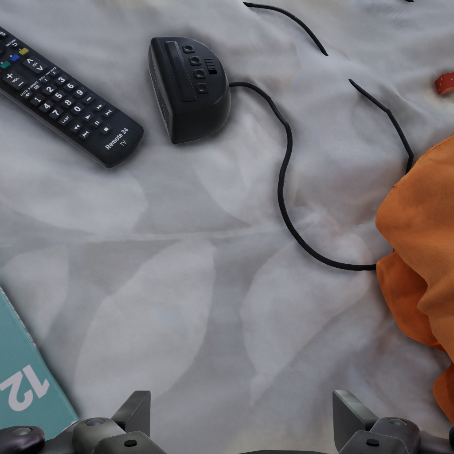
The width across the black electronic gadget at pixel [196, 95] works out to 7 centimetres.
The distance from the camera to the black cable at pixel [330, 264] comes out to 32 centimetres.
